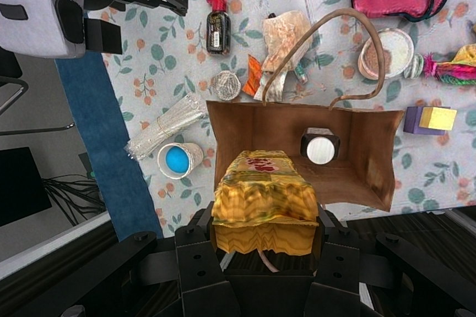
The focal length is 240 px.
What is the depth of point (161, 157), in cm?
49.3
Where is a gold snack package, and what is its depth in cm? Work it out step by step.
Location: (279, 207)
Edge pixels: (214, 201), (317, 204)
Span in pixels = √((317 - 214)² + (204 - 201)²) = 103 px
Physical span ≈ 5.5 cm
Distance = focal length × physical span / span in pixels = 240 × 5.5 / 103 = 12.8 cm
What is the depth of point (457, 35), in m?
0.421
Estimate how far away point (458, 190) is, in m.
0.471
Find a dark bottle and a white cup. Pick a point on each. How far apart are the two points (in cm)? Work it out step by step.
Dark bottle: pixel (217, 41), depth ≈ 47.1 cm
White cup: pixel (194, 149), depth ≈ 51.2 cm
Offset across the image ≈ 22.4 cm
Depth offset = 51.2 - 47.1 = 4.1 cm
Total distance = √(offset across the image² + depth offset²) = √(22.4² + 4.1²) = 22.8 cm
